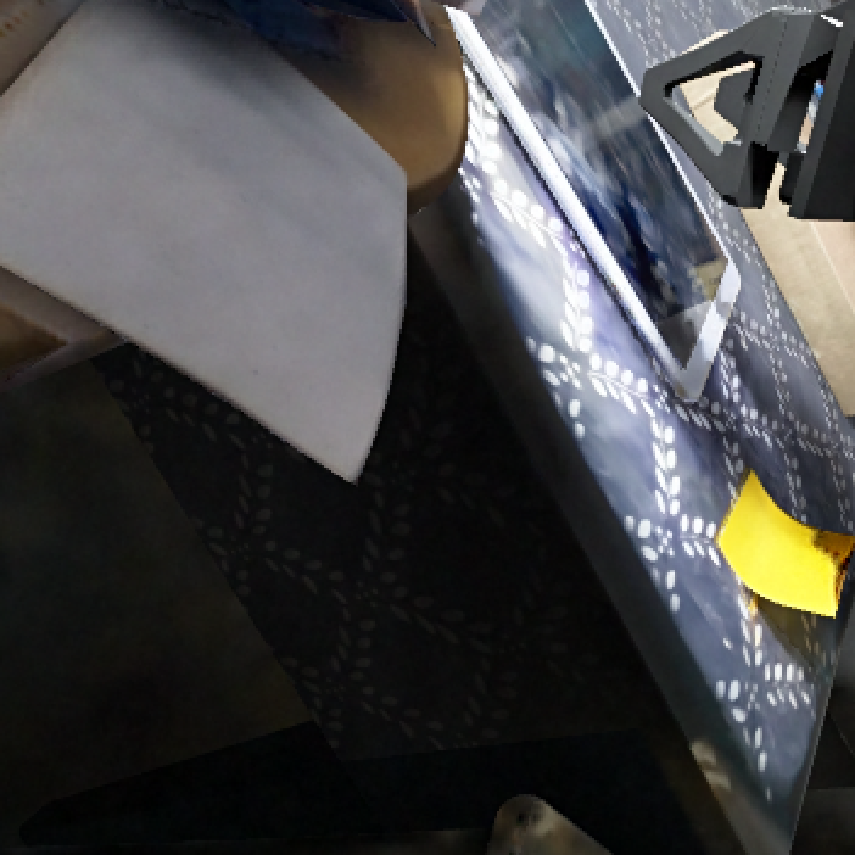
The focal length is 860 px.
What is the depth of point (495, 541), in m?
0.34
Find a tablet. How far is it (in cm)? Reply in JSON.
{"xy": [627, 154], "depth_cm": 45.5}
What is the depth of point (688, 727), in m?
0.34
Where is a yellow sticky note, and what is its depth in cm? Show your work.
Location: (758, 539)
Edges: (731, 516), (842, 588)
Size in the image = √((842 − 731)² + (588 − 516)²) = 132 px
Actual size ≈ 6.8 cm
Distance = focal length × actual size ÷ size in the image = 860 × 6.8 ÷ 132 = 44.3 cm
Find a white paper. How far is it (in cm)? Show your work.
Location: (196, 220)
Edges: (22, 73), (404, 307)
Size in the image = √((404 − 22)² + (307 − 73)²) = 448 px
Actual size ≈ 8.7 cm
Distance = focal length × actual size ÷ size in the image = 860 × 8.7 ÷ 448 = 16.7 cm
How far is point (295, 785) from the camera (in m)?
0.50
